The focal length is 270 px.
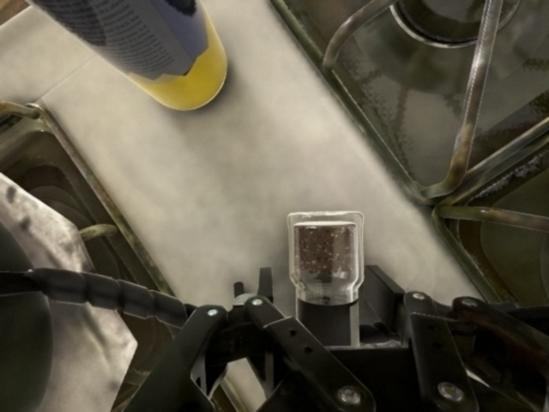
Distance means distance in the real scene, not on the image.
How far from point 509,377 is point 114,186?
0.229 meters

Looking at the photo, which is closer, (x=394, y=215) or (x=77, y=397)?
(x=77, y=397)

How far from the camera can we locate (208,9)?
182 mm

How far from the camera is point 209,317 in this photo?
4.14 inches

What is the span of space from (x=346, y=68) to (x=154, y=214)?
17.3cm

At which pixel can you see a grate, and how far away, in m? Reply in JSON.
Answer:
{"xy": [481, 55], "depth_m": 0.133}

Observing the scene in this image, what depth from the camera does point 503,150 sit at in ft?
0.530

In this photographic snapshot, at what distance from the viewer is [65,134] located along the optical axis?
191mm

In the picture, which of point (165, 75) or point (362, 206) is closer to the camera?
point (165, 75)

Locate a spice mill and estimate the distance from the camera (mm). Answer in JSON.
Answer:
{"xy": [333, 249], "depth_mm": 133}

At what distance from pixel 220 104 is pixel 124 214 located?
0.334ft

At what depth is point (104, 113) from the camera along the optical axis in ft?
0.617

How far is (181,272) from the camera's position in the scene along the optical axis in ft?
0.602

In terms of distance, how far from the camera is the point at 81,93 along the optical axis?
19.1 centimetres

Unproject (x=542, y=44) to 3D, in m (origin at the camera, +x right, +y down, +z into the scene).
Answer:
(0.187, -0.113, 0.186)

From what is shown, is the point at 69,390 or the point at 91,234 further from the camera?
the point at 91,234

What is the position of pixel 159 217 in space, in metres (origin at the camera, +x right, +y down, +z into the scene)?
(-0.079, 0.008, 0.185)

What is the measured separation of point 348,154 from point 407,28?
9.8 cm

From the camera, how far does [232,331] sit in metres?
0.108
